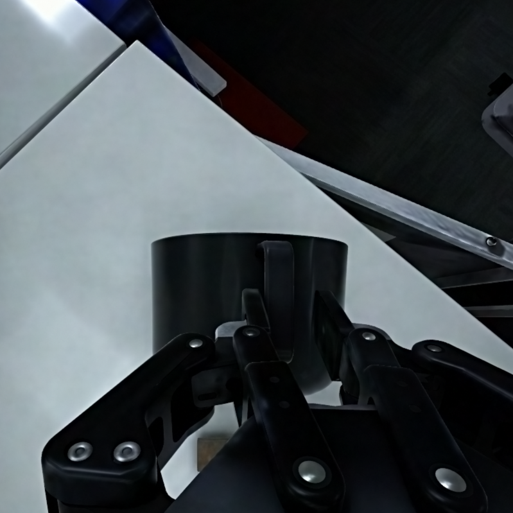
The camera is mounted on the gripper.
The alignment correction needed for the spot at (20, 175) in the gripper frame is 7.9 in to the left and 1.5 in up.
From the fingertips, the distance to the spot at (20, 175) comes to 10.5 in.
